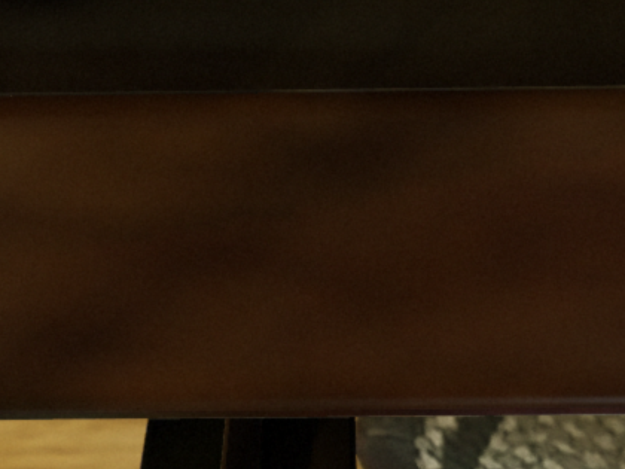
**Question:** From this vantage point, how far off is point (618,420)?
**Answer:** 94.6 cm

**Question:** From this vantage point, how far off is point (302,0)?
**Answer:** 24.6 cm

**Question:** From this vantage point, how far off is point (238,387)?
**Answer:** 7.1 cm

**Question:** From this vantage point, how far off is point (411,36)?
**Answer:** 24.7 cm

